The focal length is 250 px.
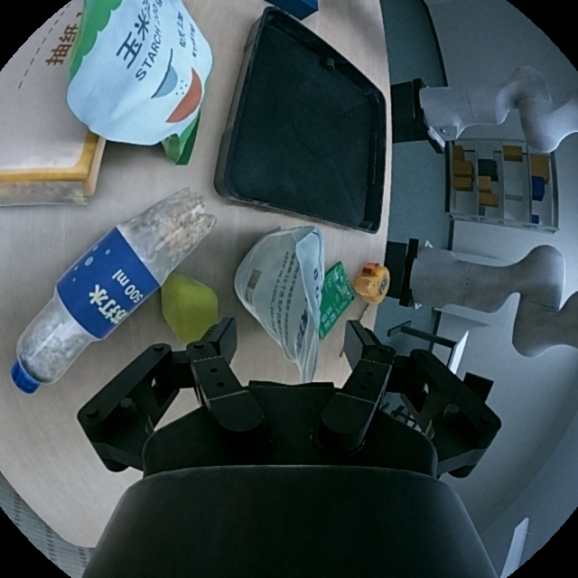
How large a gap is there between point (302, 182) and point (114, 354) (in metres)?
0.293

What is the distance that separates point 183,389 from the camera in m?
0.254

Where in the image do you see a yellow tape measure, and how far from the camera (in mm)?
(368,289), 398 mm

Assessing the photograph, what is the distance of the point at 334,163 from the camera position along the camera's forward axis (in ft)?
1.090

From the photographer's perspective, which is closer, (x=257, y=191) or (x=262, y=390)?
(x=262, y=390)

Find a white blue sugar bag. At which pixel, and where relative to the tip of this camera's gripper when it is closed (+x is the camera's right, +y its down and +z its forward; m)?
[273, 288], offset (-0.014, -0.028, 0.056)

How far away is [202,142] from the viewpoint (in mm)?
211

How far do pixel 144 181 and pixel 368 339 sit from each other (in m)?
0.221

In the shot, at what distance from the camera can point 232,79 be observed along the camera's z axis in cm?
20.7

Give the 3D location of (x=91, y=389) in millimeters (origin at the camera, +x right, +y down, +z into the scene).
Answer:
(-199, 101, 181)

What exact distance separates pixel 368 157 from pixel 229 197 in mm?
283

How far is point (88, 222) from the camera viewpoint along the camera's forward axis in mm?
161

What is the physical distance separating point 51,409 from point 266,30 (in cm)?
51.4

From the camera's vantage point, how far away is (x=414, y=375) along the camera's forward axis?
9.8 cm

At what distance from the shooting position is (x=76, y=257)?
0.159 meters

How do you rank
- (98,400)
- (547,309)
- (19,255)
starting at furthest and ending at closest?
1. (547,309)
2. (19,255)
3. (98,400)

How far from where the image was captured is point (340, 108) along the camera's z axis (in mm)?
318

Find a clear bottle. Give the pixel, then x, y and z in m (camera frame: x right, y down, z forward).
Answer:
[64, 331], at (-0.158, 0.030, 0.124)

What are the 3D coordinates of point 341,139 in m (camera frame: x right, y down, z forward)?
(0.082, -0.232, 0.333)

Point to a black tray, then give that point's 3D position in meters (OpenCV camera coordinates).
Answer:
[293,121], at (0.006, -0.215, 0.271)

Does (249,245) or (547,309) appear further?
(547,309)
